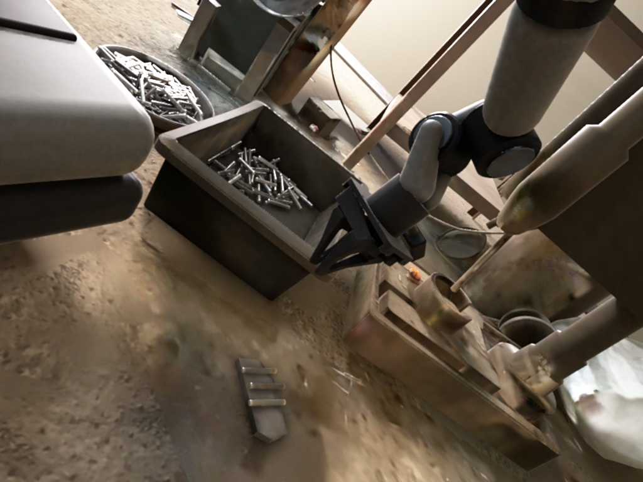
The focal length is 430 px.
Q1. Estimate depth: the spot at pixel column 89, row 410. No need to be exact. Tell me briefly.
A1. 17 inches or so.

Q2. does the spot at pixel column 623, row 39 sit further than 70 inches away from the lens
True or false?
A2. false

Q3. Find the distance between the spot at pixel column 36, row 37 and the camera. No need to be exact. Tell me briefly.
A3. Roughly 17 inches.

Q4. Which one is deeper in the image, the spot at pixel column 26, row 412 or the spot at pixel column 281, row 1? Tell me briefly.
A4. The spot at pixel column 281, row 1, I'd say.

